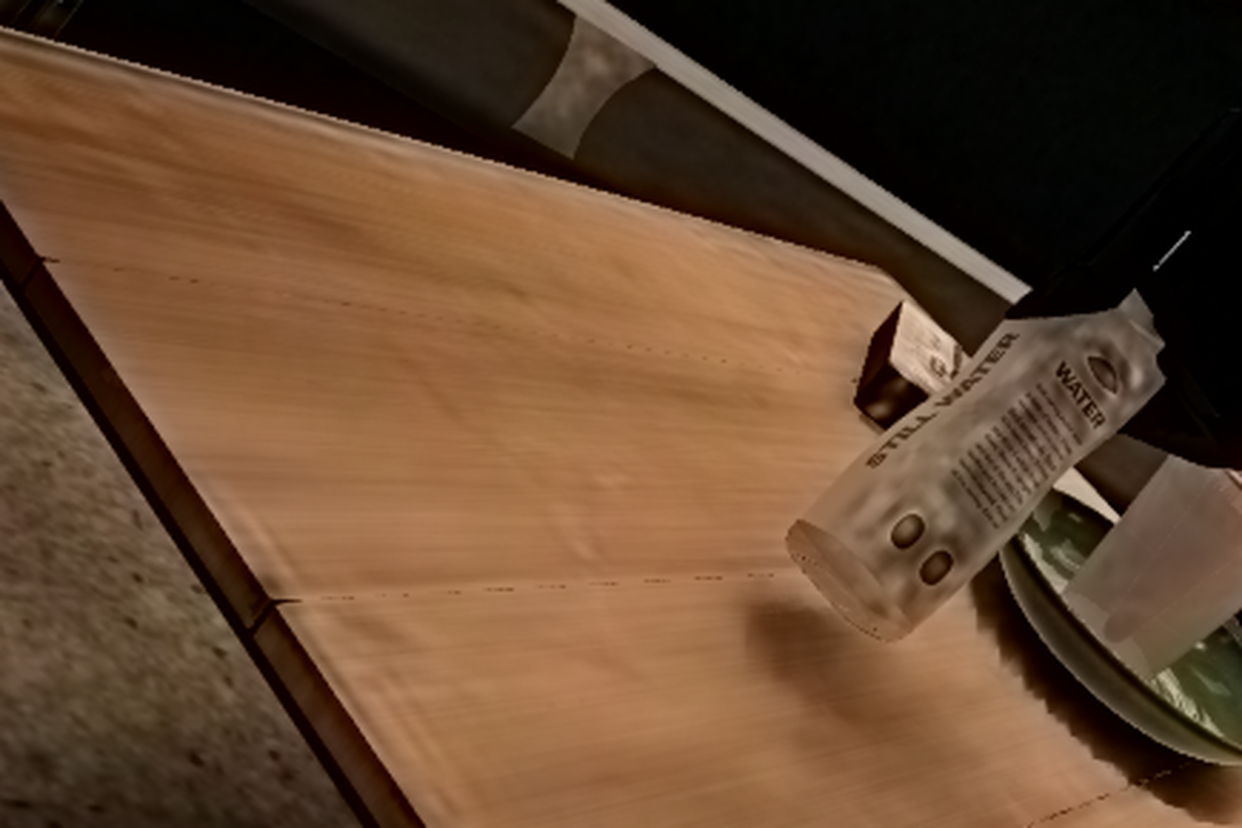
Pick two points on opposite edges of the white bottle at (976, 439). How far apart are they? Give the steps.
Physical size ≈ 6.1 cm
Edge pixels: (934, 397), (1039, 502)
Apparent size = √((1039 − 934)² + (502 − 397)²) = 148 px
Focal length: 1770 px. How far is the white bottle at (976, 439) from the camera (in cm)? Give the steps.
Distance from the camera = focal length × physical size / apparent size = 1770 × 6.1 / 148 = 73.0 cm
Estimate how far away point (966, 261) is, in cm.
161.0
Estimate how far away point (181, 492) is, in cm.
53.3
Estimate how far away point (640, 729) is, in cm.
59.2
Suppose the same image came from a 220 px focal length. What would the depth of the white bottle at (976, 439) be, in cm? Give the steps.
Distance from the camera = focal length × physical size / apparent size = 220 × 6.1 / 148 = 9.1 cm
